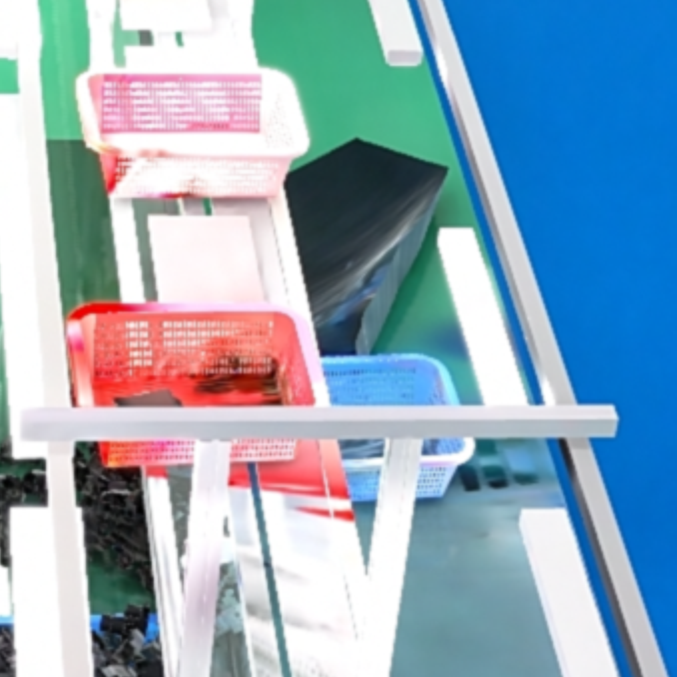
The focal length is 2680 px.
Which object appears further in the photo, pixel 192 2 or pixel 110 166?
pixel 192 2

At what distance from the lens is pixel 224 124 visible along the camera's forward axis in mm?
4936

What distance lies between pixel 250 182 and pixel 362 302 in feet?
1.029

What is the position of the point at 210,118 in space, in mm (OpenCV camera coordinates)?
(-237, -407, 4972)

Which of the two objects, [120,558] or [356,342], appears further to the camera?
[356,342]

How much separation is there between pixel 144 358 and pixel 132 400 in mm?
151

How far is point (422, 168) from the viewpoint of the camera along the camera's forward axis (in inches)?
211.53

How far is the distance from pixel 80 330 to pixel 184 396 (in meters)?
0.206

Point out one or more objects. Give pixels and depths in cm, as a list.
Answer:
- red basket (306,378): 418.3 cm

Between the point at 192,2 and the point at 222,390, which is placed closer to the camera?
the point at 222,390

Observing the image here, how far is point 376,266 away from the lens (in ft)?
16.328

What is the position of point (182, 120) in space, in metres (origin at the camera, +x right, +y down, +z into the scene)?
(-0.285, -0.399, 4.919)

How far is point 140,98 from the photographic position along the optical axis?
489.0cm

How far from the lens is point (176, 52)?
203.03 inches

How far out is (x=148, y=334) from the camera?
4.276 m

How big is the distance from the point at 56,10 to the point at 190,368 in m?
1.781

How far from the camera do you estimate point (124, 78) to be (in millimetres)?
4870

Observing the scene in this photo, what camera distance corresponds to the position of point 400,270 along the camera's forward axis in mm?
5105
